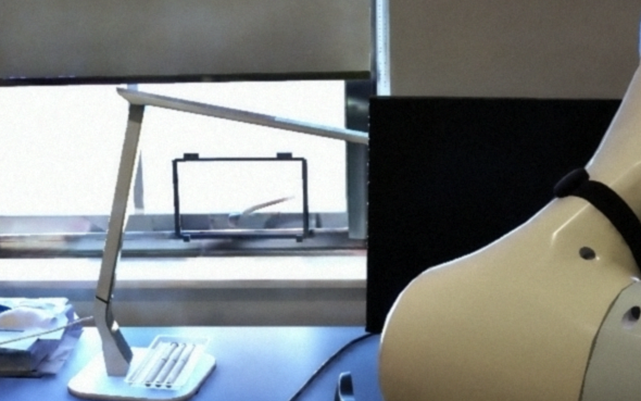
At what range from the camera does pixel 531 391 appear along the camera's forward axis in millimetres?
525

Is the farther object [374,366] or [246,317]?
[246,317]

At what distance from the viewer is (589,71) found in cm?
182.6

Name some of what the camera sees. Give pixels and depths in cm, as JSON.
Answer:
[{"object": "desk lamp", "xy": [111, 375], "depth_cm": 159.2}]

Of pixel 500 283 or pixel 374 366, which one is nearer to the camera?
pixel 500 283

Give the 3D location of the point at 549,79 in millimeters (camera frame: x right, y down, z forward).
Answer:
(359, -190, 1831)

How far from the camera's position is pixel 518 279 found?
0.557 m

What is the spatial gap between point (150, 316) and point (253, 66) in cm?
46.1

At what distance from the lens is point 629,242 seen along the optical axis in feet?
1.861

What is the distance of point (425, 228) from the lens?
1.478 meters

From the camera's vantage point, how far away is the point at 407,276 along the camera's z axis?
4.889 ft

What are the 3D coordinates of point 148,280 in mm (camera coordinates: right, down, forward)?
(-290, 135, 1913)

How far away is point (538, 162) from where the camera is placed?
1.449 metres

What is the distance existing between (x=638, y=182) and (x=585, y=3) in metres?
1.294

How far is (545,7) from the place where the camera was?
1.806 metres

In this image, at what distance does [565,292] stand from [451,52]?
131.8 cm

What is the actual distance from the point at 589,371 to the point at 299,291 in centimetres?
142.7

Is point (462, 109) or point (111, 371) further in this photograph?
point (111, 371)
